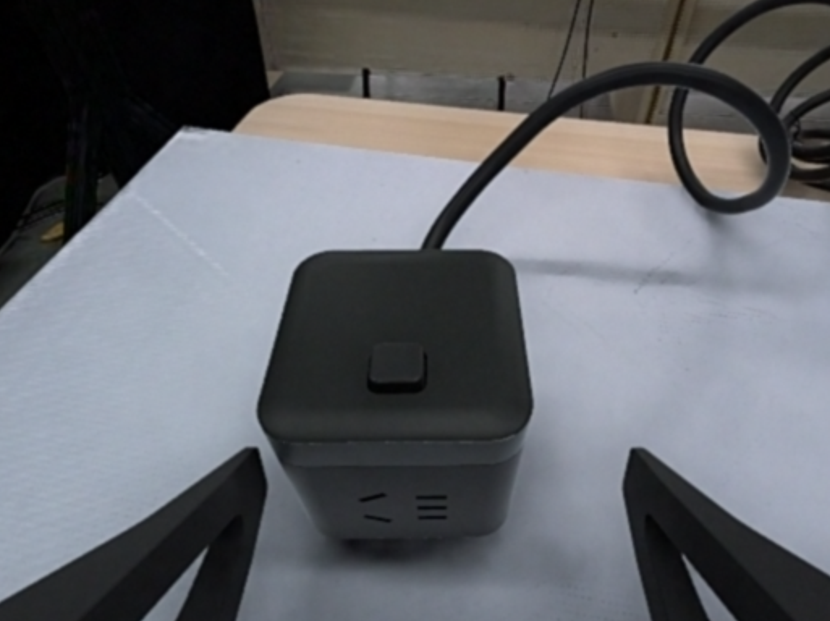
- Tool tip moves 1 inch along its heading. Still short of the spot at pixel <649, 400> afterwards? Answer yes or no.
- Yes.
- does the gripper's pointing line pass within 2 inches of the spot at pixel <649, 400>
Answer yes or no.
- No.
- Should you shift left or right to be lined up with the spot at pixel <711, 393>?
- Right.
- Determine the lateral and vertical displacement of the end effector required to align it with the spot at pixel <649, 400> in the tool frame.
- 3 inches right, 1 inch down.
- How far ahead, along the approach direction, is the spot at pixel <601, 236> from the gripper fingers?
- 5 inches.
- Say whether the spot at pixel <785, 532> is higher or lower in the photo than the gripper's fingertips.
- In the photo, the spot at pixel <785, 532> appears lower than the gripper's fingertips.
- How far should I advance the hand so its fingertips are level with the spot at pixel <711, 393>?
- 2 inches.
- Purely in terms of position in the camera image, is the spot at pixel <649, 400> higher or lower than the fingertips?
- In the camera image, the spot at pixel <649, 400> appears higher than the fingertips.
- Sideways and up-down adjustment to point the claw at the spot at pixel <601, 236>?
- 3 inches right, 0 inches up.
